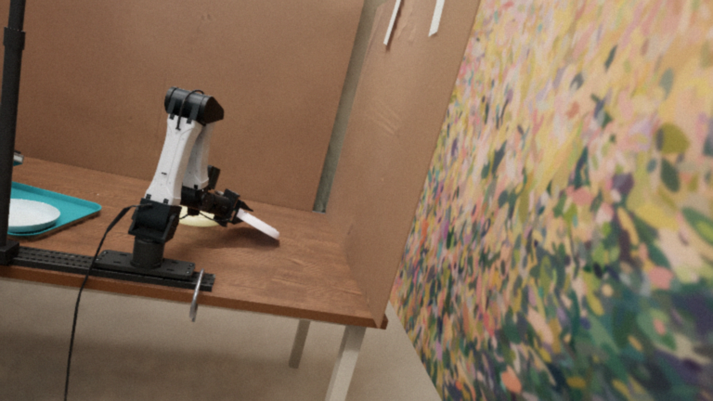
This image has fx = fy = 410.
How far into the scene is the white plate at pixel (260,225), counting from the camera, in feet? 4.0
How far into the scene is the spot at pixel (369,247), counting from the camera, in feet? 3.8
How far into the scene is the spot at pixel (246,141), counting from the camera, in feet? 5.3
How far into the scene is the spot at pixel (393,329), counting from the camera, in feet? 8.1
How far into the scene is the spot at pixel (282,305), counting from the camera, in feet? 3.2
